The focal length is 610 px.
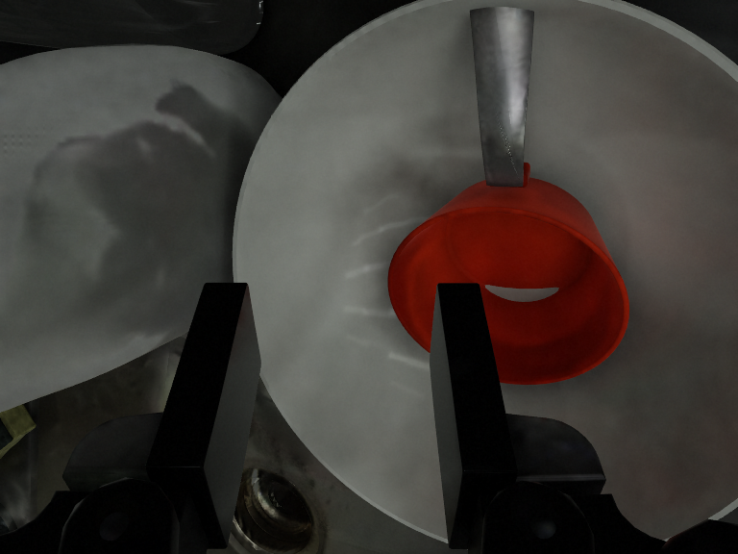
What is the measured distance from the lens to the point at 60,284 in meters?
0.17

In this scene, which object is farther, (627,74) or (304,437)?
(304,437)

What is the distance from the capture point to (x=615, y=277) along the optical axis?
18.1 cm

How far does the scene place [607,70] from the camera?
171mm

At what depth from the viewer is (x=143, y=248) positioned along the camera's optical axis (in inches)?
7.16

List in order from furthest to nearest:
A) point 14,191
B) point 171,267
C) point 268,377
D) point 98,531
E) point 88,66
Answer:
1. point 268,377
2. point 171,267
3. point 88,66
4. point 14,191
5. point 98,531

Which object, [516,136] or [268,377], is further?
[268,377]

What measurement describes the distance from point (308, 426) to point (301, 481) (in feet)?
1.02

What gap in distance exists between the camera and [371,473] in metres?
0.22

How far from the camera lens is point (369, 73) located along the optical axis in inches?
7.36

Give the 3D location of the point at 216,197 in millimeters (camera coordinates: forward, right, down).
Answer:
(206, -52, -27)

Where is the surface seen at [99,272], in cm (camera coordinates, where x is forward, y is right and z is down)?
(17.3, -7.7, -0.1)

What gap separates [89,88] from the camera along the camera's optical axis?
0.545ft

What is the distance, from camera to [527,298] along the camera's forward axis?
24.2 cm

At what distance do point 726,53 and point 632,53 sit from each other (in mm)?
68

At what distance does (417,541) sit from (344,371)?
0.975ft

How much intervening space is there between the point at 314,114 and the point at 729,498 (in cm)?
16.5

